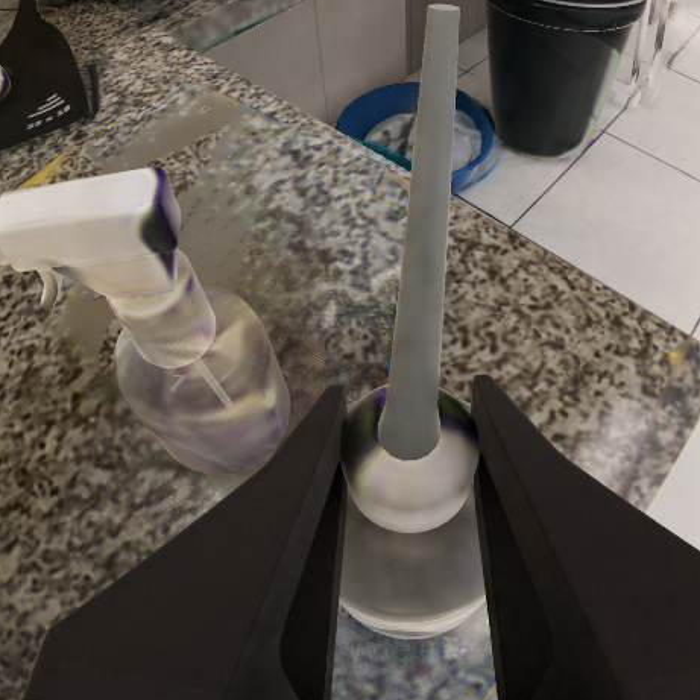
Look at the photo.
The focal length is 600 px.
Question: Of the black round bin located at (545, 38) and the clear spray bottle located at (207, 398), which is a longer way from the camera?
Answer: the black round bin

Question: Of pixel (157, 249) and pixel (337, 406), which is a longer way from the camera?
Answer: pixel (157, 249)

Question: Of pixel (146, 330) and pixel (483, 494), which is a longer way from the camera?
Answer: pixel (146, 330)

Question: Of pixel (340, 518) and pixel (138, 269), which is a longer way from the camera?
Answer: pixel (138, 269)

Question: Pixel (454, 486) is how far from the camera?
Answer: 100 mm

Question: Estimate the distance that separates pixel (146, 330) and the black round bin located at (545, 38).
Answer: 1128 mm

